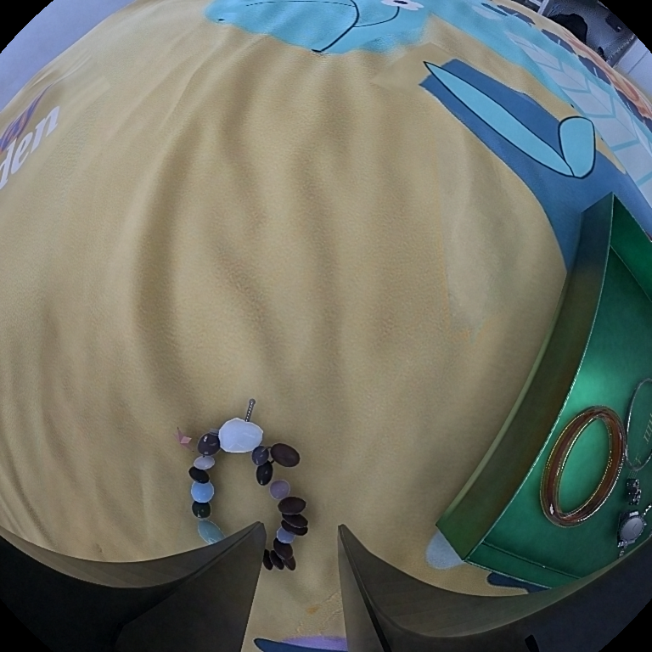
**What's the distance from my viewpoint to the spot at x=511, y=468?**
About 3.7 in

**The bead bracelet at x=251, y=437 is how far from the camera?**
About 4.2 in

**Give me the range from the camera to the thin silver bangle at x=627, y=413.**
About 4.4 in

